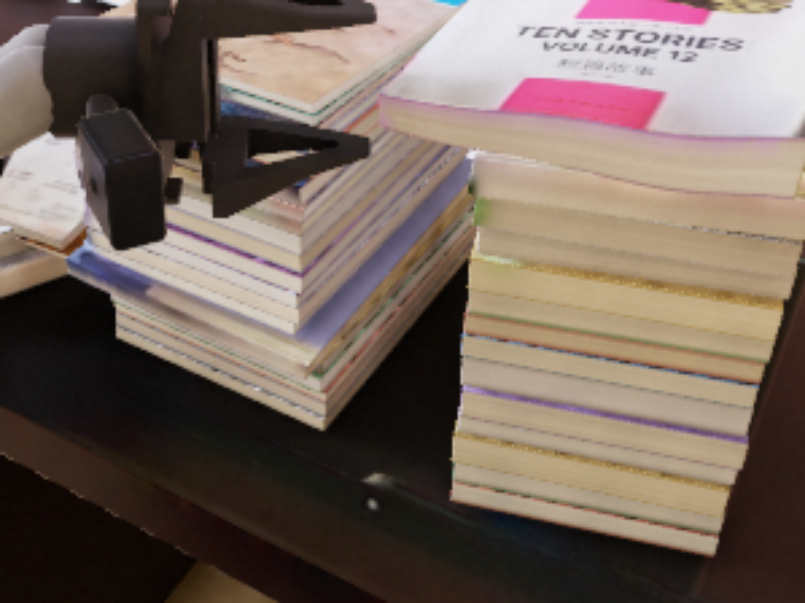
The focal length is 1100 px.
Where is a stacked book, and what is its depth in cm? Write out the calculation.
Pixel: (639, 531)
Opposite edges: (452, 492), (715, 545)
Apparent size = √((715 − 452)² + (545 − 492)²) = 268 px
True size ≈ 15.5 cm
Depth = focal length × true size ÷ apparent size = 1100 × 15.5 ÷ 268 = 63.6 cm
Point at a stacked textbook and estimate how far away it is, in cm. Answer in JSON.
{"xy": [284, 238], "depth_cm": 67.6}
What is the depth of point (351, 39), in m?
0.70
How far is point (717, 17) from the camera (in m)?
0.51
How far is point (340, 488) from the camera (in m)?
0.71
